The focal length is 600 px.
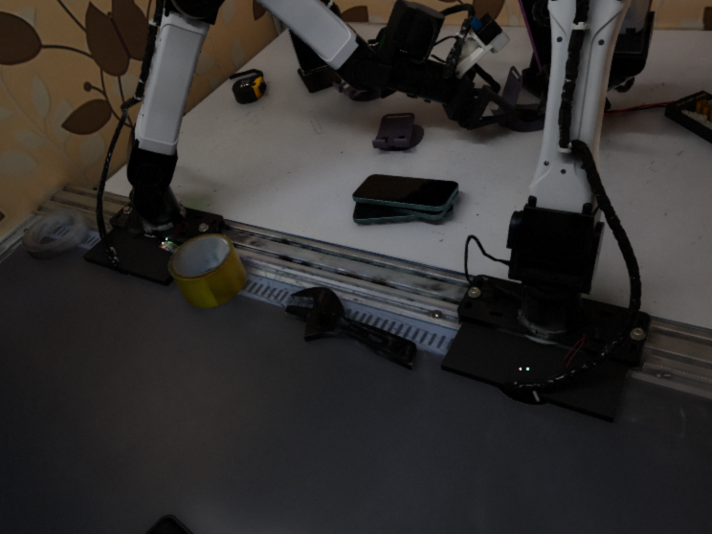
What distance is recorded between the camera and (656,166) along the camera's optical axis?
843mm

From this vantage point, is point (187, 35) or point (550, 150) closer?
point (550, 150)

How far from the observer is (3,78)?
999 millimetres

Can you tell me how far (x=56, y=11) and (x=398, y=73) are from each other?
628mm

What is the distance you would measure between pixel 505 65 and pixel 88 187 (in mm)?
834

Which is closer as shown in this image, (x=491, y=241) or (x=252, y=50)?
(x=491, y=241)

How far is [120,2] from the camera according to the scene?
3.784 ft

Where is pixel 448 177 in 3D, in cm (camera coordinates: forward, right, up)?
(92.1, 14.1, 13.7)

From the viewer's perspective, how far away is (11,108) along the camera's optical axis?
3.347 ft

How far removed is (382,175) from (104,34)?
63.4cm

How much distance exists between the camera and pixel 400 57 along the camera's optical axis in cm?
88.1

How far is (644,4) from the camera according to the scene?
65.9 cm

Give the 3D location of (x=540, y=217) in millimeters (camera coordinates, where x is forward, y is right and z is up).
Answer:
(583, 178, 48)

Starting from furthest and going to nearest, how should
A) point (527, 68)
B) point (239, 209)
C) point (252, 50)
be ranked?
point (252, 50), point (527, 68), point (239, 209)

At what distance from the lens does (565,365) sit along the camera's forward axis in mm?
630

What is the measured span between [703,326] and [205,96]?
3.707ft

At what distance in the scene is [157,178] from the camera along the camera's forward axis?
86.1cm

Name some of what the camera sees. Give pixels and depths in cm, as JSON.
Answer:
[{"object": "purple-grey phone stand", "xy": [411, 136], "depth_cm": 102.1}, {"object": "translucent tape roll", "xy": [80, 229], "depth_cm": 98.5}, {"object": "black adjustable wrench", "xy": [325, 313], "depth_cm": 75.0}, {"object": "black phone", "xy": [366, 215], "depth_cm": 87.5}, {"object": "yellow tape roll", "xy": [220, 250], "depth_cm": 85.0}]
